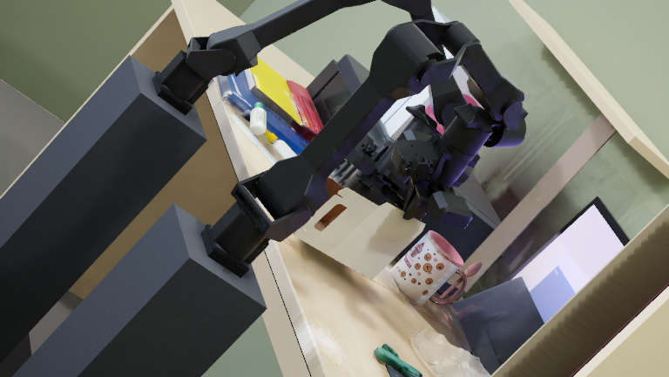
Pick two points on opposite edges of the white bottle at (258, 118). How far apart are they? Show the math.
True size ≈ 5.0 cm
Endpoints: (258, 107), (258, 135)
Apparent size = 135 − 107 = 28 px
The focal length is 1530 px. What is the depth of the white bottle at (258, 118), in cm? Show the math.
Depth = focal length × true size ÷ apparent size = 1530 × 5.0 ÷ 28 = 273.2 cm
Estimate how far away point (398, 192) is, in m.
2.553
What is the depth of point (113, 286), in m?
2.106
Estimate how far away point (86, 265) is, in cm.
252.6
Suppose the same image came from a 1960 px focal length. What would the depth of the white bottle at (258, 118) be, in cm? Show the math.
Depth = focal length × true size ÷ apparent size = 1960 × 5.0 ÷ 28 = 350.0 cm
